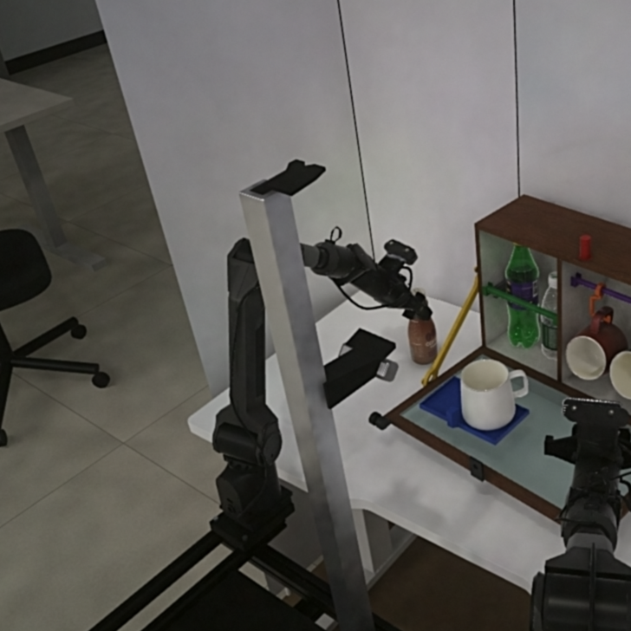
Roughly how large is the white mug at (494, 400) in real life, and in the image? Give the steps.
Real size ≈ 11.9 cm
Endpoints: (493, 359), (496, 428)
Size in the image = sqrt((496 - 493)^2 + (428 - 359)^2) = 69 px
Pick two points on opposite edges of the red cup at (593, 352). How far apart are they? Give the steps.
Real size ≈ 11.3 cm
Endpoints: (574, 374), (617, 326)
Size in the image = sqrt((617 - 574)^2 + (374 - 326)^2) = 64 px
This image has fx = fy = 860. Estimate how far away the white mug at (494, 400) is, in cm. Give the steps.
Distance = focal length * real size / size in the image = 860 * 11.9 / 69 = 148.3 cm
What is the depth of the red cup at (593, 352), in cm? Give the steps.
Distance = focal length * real size / size in the image = 860 * 11.3 / 64 = 151.8 cm
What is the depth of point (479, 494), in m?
1.447
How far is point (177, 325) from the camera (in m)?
3.250
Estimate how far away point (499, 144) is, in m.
1.641
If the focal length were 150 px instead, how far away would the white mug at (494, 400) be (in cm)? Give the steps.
Distance = focal length * real size / size in the image = 150 * 11.9 / 69 = 25.9 cm
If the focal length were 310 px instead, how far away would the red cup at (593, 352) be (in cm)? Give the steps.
Distance = focal length * real size / size in the image = 310 * 11.3 / 64 = 54.7 cm
